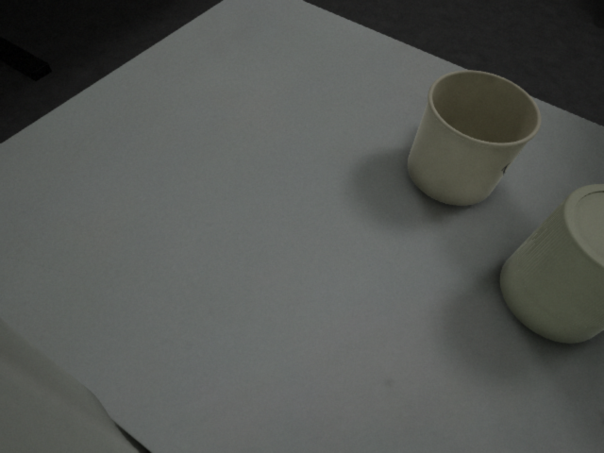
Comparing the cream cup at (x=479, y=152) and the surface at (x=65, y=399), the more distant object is the cream cup at (x=479, y=152).
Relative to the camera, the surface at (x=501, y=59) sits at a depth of 1836mm.
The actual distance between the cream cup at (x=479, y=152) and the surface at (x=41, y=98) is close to 1601mm.
